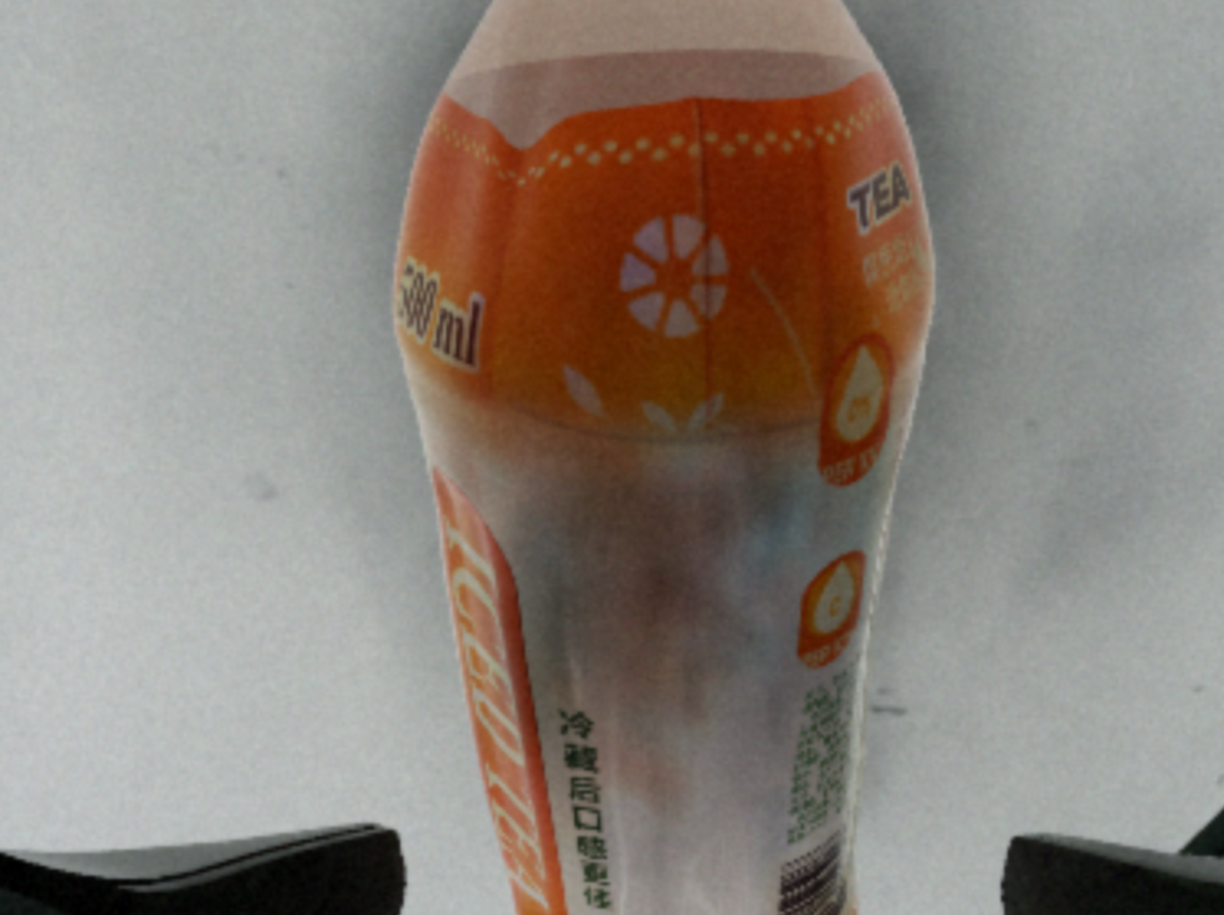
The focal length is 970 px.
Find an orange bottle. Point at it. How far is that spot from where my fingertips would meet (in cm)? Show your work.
Where the fingertips would meet: at (692, 838), depth ≈ 12.3 cm
Orange bottle: at (710, 503), depth ≈ 9.3 cm
Ahead = object depth - fingertip depth = 9.3 - 12.3 = -3.0 cm
Right of the fingertips ≈ 0.2 cm
Down from the fingertips ≈ -4.9 cm
Distance = sqrt(ahead^2 + right^2 + down^2) = sqrt((-3.0)^2 + 0.2^2 + (-4.9)^2) = 5.7 cm
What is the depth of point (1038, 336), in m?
0.154
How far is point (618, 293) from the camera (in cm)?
8.1
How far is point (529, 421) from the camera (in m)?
0.090
